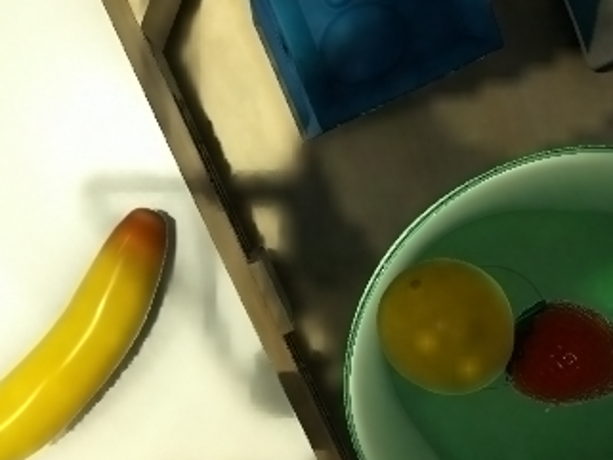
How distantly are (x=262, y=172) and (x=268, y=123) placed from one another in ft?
0.069

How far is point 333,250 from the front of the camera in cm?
30.0

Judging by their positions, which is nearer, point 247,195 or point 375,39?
point 375,39

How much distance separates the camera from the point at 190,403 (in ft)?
1.006

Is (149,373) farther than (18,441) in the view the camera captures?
Yes

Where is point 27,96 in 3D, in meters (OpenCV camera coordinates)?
(-0.123, -0.058, 0.290)

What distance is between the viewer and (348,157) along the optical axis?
0.972ft

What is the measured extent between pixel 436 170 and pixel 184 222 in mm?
115

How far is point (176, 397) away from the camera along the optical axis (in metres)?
0.306

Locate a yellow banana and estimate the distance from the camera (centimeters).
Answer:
(119, 306), 26.9 centimeters

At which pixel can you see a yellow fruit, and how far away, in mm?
[443,319], 247 mm

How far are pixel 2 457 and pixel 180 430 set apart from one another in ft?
0.267

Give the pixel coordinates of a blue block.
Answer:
(375, 29)

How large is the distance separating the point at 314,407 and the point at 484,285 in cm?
8.1

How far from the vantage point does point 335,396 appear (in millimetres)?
306

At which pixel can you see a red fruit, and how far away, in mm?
(568, 367), 262 mm

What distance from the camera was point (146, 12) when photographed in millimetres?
240

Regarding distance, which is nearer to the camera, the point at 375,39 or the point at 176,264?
the point at 375,39

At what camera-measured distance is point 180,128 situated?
0.243 meters

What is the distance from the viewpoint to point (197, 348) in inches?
11.99

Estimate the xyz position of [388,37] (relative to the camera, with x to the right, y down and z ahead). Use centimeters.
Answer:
(2.2, -5.1, 18.8)
